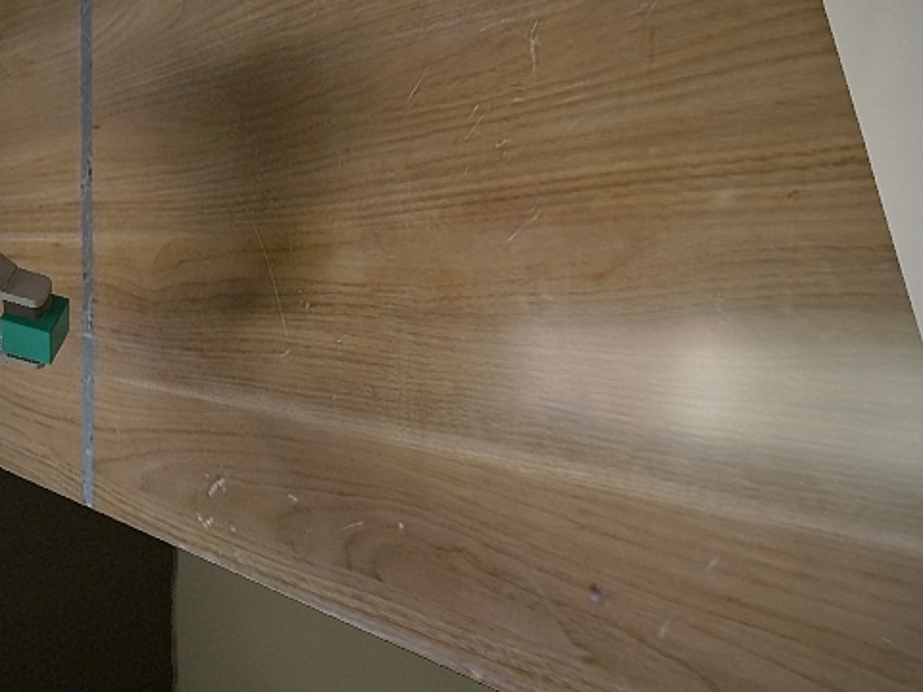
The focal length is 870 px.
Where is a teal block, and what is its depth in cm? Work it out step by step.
Position in the image: (54, 333)
Edge pixels: (0, 329), (68, 329)
Size in pixels = 68 − 0 = 68 px
Actual size ≈ 3.3 cm
Depth = focal length × actual size / size in pixels = 870 × 3.3 / 68 = 42.2 cm
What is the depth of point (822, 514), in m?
0.306
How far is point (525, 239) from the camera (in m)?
0.392
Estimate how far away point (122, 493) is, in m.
0.679
